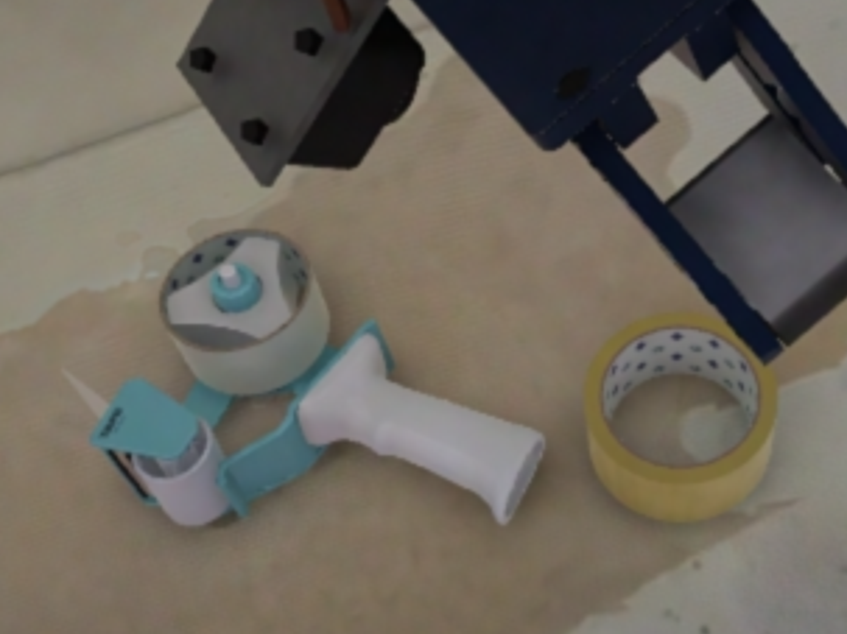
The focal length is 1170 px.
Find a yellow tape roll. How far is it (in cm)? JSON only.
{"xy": [616, 465], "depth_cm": 55.9}
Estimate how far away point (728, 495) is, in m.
0.572
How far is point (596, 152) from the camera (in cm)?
16.2
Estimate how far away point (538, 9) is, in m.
0.128
